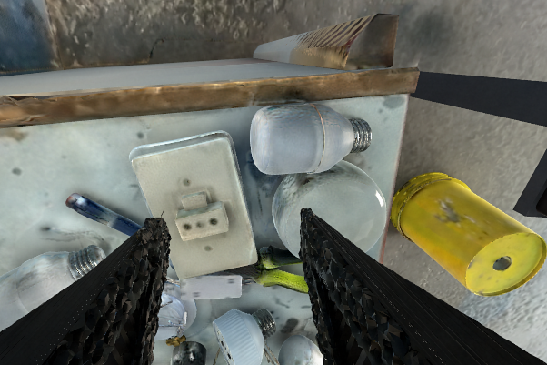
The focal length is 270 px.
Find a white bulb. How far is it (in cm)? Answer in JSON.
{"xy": [279, 150], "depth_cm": 16.4}
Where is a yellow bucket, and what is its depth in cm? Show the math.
Position in the image: (451, 212)
Endpoints: (442, 267), (488, 202)
Size in pixels = √((488 - 442)² + (267 - 202)²) = 80 px
Actual size ≈ 26.8 cm
Distance from the camera = focal length × actual size / size in pixels = 270 × 26.8 / 80 = 90.5 cm
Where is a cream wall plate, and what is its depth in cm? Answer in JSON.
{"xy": [215, 230], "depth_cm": 19.1}
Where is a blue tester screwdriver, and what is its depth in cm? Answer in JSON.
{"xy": [106, 215], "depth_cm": 21.4}
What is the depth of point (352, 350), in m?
0.069
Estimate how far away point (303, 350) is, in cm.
27.8
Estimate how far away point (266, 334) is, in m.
0.260
